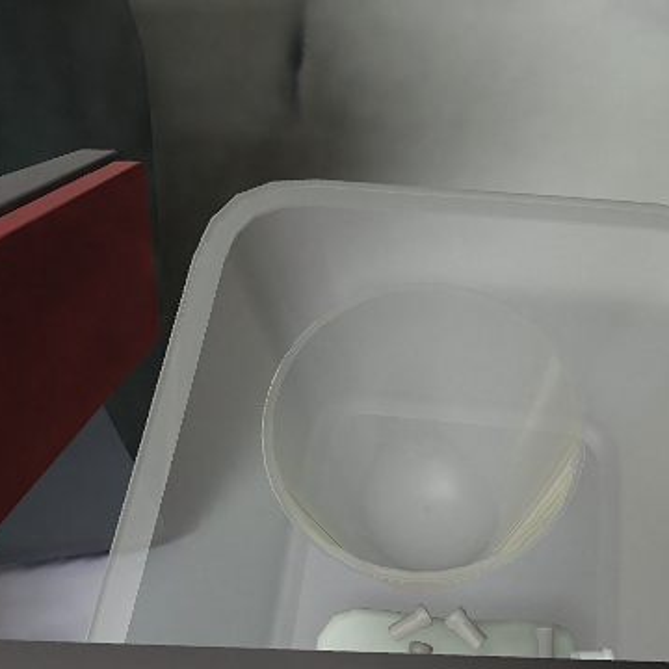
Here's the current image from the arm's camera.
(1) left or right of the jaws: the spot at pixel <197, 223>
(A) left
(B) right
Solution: A
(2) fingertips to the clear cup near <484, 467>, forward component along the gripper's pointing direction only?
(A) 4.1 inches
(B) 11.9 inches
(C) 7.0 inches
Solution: A
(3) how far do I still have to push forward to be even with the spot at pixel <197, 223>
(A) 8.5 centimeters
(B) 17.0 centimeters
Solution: B
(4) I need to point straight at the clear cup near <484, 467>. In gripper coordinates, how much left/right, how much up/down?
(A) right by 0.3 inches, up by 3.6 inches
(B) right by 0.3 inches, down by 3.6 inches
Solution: B
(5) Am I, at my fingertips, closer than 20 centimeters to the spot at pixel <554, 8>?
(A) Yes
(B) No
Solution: B
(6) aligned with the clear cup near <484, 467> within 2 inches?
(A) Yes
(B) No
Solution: B
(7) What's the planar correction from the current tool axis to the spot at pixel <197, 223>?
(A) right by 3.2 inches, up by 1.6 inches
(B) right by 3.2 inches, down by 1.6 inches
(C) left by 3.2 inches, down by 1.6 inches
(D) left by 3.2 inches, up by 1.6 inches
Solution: C
